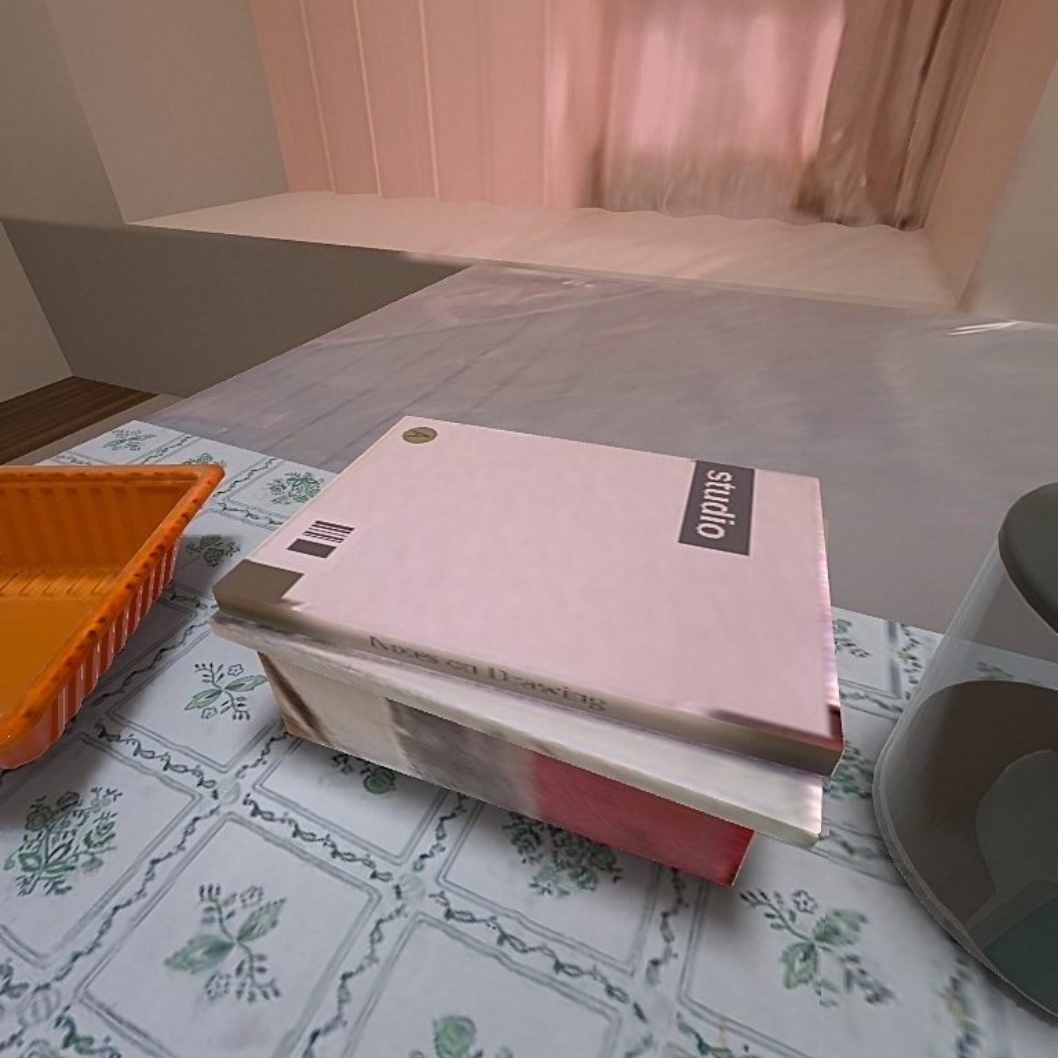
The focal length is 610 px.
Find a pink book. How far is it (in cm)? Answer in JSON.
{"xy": [671, 631], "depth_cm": 22.1}
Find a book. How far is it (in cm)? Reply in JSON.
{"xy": [708, 773], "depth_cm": 19.1}
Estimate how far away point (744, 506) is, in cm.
28.6
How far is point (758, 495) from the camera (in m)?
0.294
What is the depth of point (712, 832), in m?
0.226
